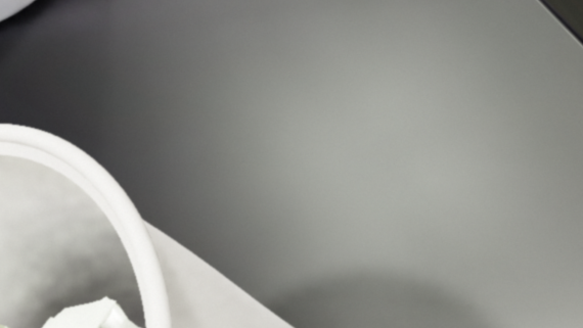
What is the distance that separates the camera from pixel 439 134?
0.296 meters

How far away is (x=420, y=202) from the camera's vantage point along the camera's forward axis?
0.293 m

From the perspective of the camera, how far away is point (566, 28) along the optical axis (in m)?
0.289

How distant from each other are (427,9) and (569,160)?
56mm

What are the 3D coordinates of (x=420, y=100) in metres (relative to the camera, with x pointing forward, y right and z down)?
(0.302, 0.031, -0.015)

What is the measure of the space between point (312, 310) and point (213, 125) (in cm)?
6.1

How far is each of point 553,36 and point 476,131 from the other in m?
0.028

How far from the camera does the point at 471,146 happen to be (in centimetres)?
29.1

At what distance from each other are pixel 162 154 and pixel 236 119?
24 millimetres

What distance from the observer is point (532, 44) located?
292mm

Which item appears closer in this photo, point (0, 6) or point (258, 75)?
point (258, 75)

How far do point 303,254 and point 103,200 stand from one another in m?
0.112

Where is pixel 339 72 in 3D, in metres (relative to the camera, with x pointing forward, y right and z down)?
(0.316, 0.012, -0.023)

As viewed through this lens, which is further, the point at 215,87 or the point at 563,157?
the point at 215,87

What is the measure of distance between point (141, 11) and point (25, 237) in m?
0.123

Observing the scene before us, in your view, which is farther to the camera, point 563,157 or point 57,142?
point 563,157

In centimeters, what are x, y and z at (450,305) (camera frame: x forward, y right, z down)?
(28.1, 3.6, 3.2)

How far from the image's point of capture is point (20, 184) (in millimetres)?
227

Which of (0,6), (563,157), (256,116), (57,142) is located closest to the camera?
(57,142)

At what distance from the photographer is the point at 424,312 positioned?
0.283 metres

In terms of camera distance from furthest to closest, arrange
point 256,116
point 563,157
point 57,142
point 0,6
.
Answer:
1. point 0,6
2. point 256,116
3. point 563,157
4. point 57,142

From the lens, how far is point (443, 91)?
29.9 cm

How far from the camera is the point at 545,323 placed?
0.269 meters
